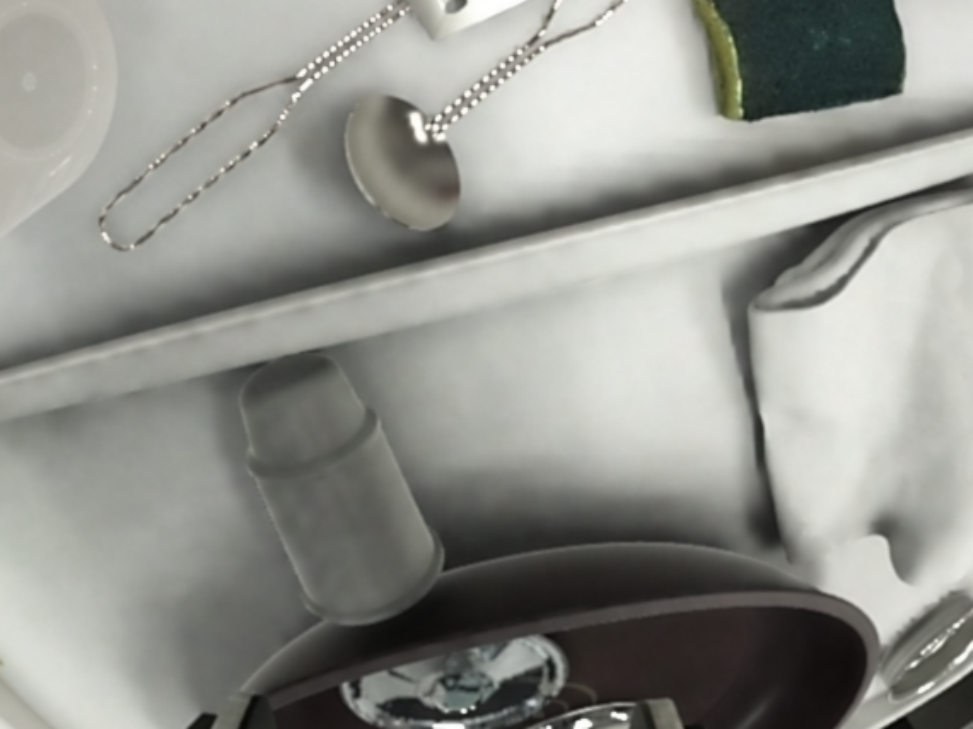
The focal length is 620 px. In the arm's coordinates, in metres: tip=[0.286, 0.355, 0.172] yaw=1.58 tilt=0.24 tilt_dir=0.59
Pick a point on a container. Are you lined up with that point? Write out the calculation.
Container: at (359, 559)
Going straight down, the gripper lands at: (422, 461)
Error right in the image ~ -0.019 m
Error up in the image ~ -0.001 m
Image right, in the arm's axes = (cos(yaw), sin(yaw)) = (cos(1.58), sin(1.58)) = (-0.009, 1.000)
Image up, in the arm's axes = (-sin(yaw), cos(yaw)) = (-1.000, -0.009)
Move = error right * image right + error up * image up = -0.019 * (-0.009, 1.000) + (-0.001) * (-1.000, -0.009) = (0.001, -0.019) m
Target = tip + move = (0.286, 0.355) + (0.001, -0.019) = (0.287, 0.336) m
Distance to move = sqrt(0.001**2 + (-0.019)**2) = 0.019 m
Lined up (within 0.02 m)? 0.019 < 0.02, so yes
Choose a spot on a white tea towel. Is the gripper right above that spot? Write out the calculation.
White tea towel: at (879, 424)
Going straight down, the gripper lands at: (422, 461)
Error right in the image ~ 0.157 m
Error up in the image ~ 0.009 m
Image right, in the arm's axes = (cos(yaw), sin(yaw)) = (cos(1.58), sin(1.58)) = (-0.009, 1.000)
Image up, in the arm's axes = (-sin(yaw), cos(yaw)) = (-1.000, -0.009)
Move = error right * image right + error up * image up = 0.157 * (-0.009, 1.000) + 0.009 * (-1.000, -0.009) = (-0.010, 0.157) m
Target = tip + move = (0.286, 0.355) + (-0.010, 0.157) = (0.276, 0.512) m
Distance to move = sqrt((-0.010)**2 + 0.157**2) = 0.157 m
Lined up (within 0.02 m)? 0.157 >= 0.02, so no
